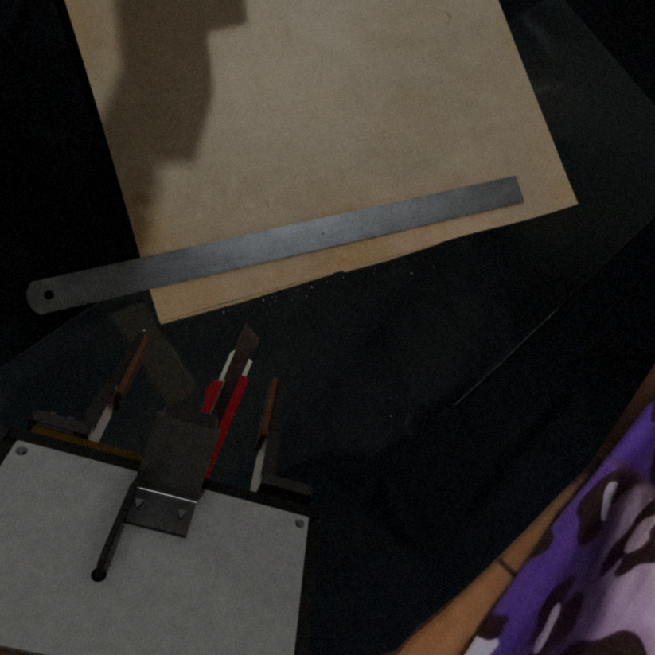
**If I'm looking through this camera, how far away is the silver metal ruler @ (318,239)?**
50.3 centimetres.

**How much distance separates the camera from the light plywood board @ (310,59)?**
52.9 centimetres.

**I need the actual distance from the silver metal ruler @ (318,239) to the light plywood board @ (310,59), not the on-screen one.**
16.9 centimetres.

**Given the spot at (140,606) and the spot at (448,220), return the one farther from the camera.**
The spot at (448,220).

